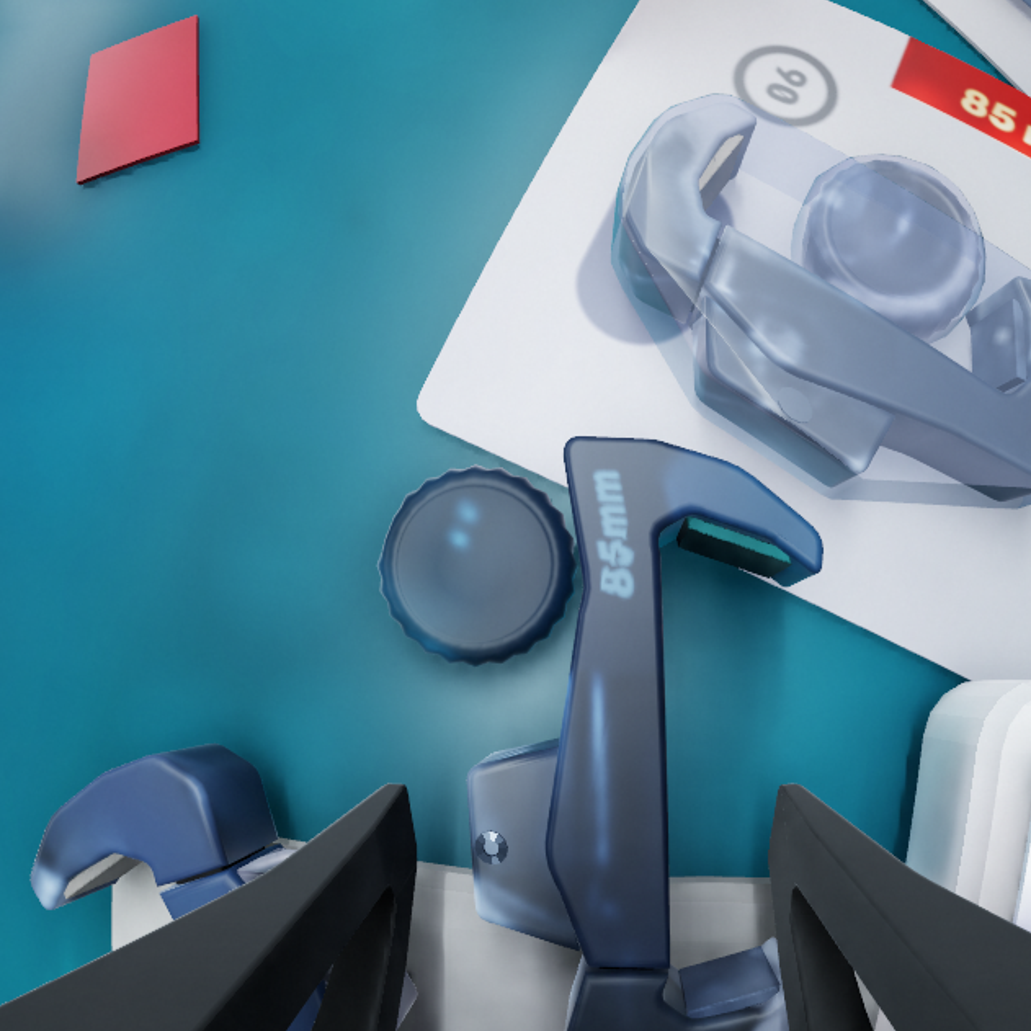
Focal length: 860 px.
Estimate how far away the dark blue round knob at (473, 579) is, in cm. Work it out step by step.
Physical size ≈ 3.1 cm
Edges: (440, 656), (518, 475)
Apparent size = sqrt((518 - 440)^2 + (656 - 475)^2) = 197 px
Depth = focal length * physical size / apparent size = 860 * 3.1 / 197 = 13.5 cm
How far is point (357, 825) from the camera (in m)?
0.095
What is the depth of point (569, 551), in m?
0.136
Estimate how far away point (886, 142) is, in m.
0.149
